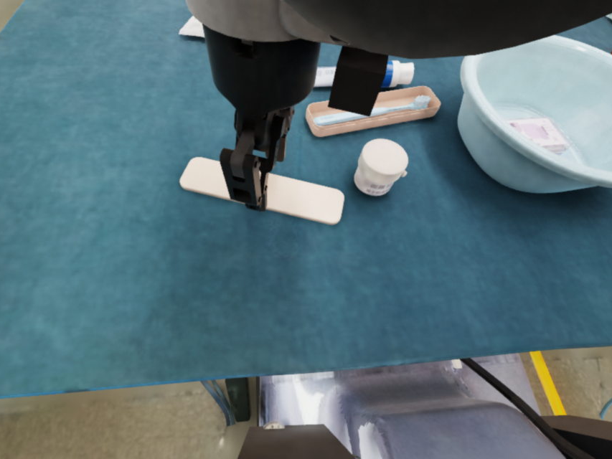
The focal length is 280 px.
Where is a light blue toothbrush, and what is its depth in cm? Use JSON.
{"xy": [328, 120], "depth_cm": 39.2}
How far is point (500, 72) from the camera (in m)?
0.411
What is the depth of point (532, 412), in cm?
42.0
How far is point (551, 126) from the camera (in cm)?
38.6
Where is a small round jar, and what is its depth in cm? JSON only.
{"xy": [376, 190], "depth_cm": 33.6}
